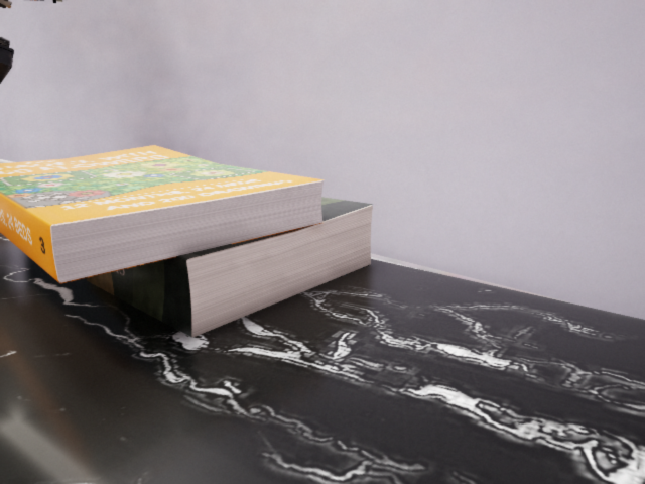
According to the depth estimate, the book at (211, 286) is 8.6 in from the camera.
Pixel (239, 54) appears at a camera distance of 17.7 in.
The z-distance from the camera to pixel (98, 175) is 10.7 in.
